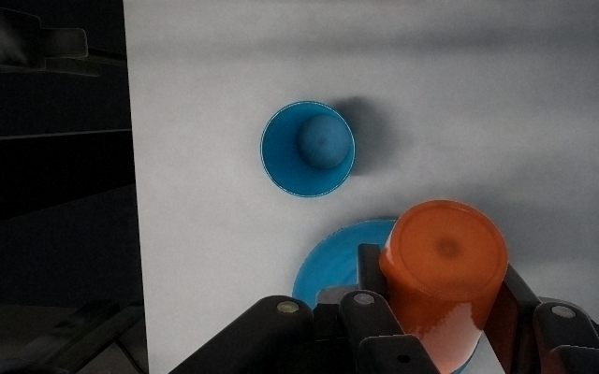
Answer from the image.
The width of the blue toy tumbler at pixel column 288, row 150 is 0.042 meters.
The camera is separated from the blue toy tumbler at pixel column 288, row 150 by 0.255 meters.
